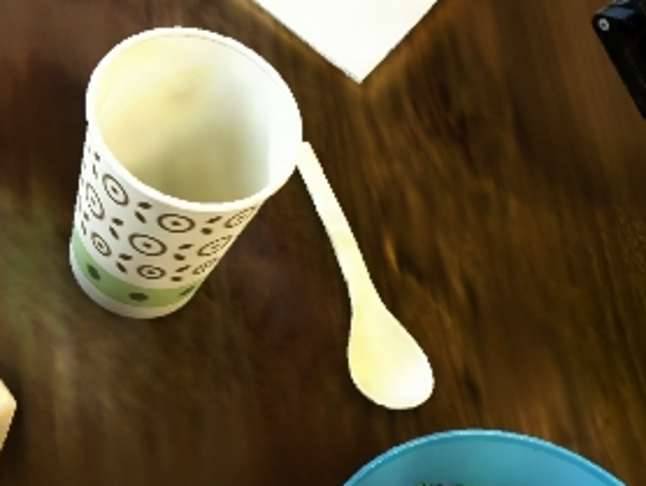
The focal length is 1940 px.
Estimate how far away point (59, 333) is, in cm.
81.9
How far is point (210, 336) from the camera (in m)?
0.841
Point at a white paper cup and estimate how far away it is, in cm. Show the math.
Position in the image: (214, 149)
Endpoints: (86, 103), (241, 231)
Size in pixels = √((241 − 86)² + (231 − 103)²) = 201 px
Actual size ≈ 8.1 cm
Distance from the camera = focal length × actual size ÷ size in pixels = 1940 × 8.1 ÷ 201 = 78.2 cm
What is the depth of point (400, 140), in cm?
93.6
